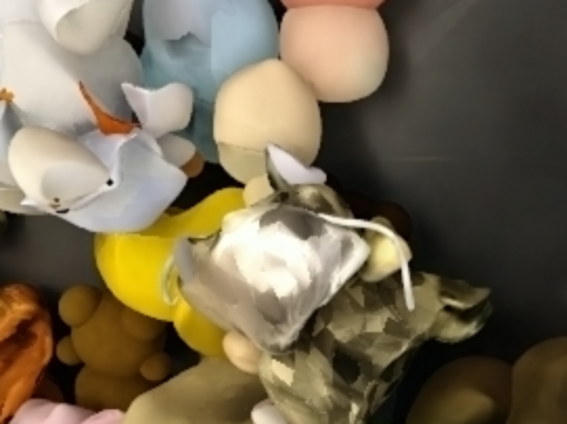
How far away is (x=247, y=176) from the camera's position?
141mm

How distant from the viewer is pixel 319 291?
3.94 inches

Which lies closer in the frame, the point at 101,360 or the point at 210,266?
the point at 210,266

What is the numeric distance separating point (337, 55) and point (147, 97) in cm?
4.3

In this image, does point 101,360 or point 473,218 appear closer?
point 473,218

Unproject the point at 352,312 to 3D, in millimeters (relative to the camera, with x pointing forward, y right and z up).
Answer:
(114, 15, -22)

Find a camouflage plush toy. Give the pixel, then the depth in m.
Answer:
[314, 301], 0.100 m

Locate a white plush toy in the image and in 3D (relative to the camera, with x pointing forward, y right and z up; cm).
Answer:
(93,88), at (12.3, -3.8, 2.5)

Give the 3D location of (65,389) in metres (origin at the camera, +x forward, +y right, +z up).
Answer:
(0.219, -0.081, -0.069)

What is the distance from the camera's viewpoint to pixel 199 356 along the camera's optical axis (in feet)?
0.64

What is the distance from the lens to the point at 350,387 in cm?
10.7

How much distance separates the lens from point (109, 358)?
0.18m

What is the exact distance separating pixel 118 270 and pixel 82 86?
0.06 meters

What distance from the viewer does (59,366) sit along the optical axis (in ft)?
0.71

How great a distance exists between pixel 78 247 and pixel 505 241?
14.0 cm

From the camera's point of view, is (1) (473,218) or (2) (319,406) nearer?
(2) (319,406)

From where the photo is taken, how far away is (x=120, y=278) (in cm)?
15.5

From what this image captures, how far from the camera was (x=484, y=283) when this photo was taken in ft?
0.51

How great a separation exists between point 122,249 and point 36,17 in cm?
5.9
